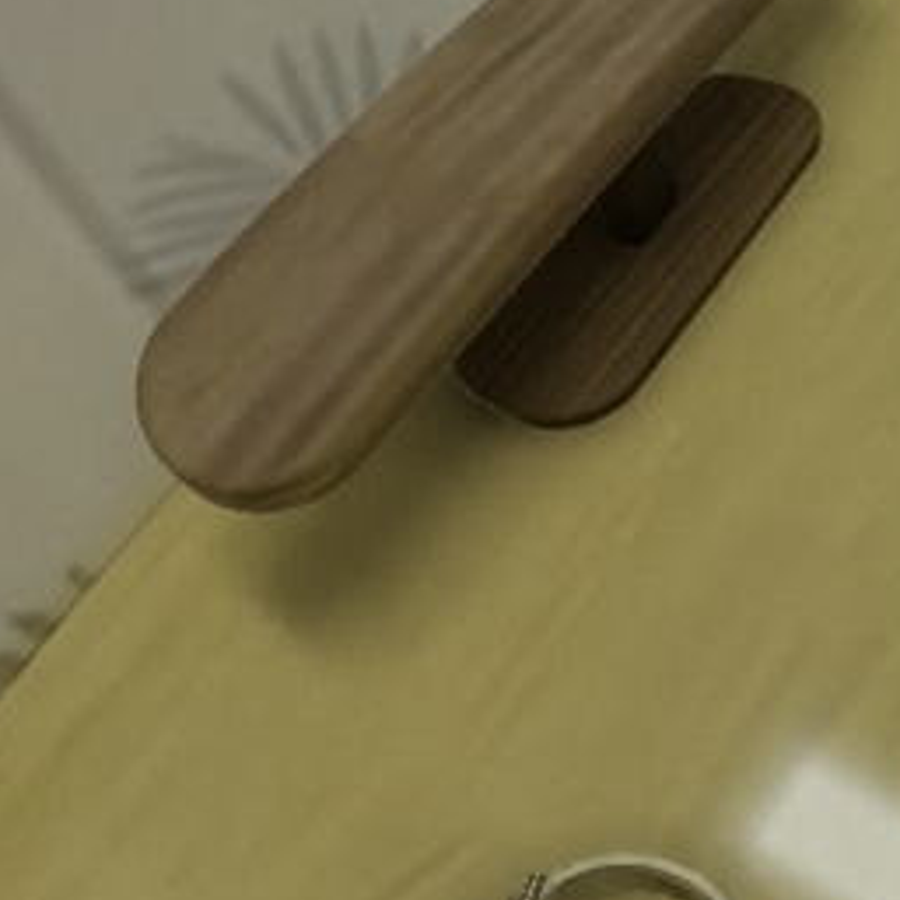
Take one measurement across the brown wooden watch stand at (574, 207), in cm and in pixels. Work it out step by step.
Real span ≈ 8.9 cm
Edges: (427, 51), (686, 326)
Span in pixels = sqrt((686 - 427)^2 + (326 - 51)^2) = 378 px
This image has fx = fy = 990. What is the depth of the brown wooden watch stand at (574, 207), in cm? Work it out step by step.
Depth = focal length * real span / span in pixels = 990 * 8.9 / 378 = 23.3 cm
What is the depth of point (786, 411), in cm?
22.1
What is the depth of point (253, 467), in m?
0.168
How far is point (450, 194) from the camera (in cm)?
19.0
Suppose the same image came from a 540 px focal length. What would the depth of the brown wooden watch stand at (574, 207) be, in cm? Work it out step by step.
Depth = focal length * real span / span in pixels = 540 * 8.9 / 378 = 12.7 cm
